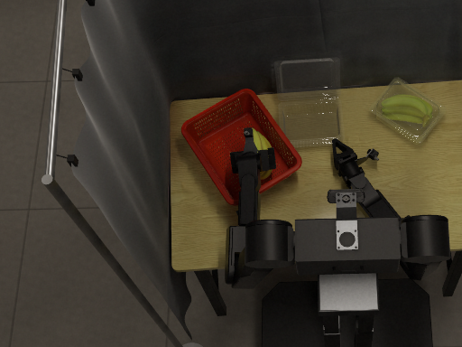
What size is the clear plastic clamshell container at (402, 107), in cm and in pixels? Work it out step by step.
True span ≈ 21.0 cm
Edge pixels: (381, 93), (433, 128)
Apparent span = sqrt((433 - 381)^2 + (128 - 93)^2) = 63 px
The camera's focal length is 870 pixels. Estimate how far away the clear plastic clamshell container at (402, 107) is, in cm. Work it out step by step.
Depth = focal length * true span / apparent span = 870 * 21.0 / 63 = 290.0 cm
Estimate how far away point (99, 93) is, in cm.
197.4
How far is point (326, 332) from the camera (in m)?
2.447
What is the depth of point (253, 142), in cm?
269.0
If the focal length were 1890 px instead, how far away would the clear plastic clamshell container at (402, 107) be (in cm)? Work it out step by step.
Depth = focal length * true span / apparent span = 1890 * 21.0 / 63 = 630.0 cm
